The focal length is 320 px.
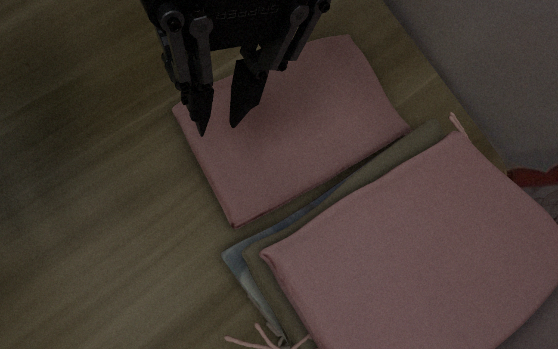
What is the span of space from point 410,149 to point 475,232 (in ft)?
0.343

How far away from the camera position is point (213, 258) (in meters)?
0.361

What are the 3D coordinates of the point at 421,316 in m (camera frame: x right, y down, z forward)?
(0.114, 0.114, 0.263)

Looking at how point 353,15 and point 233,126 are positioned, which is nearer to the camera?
point 233,126

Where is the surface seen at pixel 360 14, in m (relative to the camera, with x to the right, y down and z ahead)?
(0.113, -0.223, 0.451)

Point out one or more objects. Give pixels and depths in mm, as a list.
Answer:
- pink scarf (462,292): 273 mm

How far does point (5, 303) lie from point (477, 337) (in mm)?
432

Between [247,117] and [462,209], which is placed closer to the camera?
[462,209]

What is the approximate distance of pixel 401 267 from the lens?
27.7 cm

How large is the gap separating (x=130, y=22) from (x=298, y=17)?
307 millimetres

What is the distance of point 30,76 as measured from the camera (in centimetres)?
34.9

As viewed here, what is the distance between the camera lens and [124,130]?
361 millimetres

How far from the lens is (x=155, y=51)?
382 mm

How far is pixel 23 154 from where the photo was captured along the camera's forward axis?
0.336 metres

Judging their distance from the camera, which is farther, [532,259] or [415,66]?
[415,66]

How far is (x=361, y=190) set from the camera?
307mm

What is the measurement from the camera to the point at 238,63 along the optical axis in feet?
0.679

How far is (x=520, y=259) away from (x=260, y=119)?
0.281 m
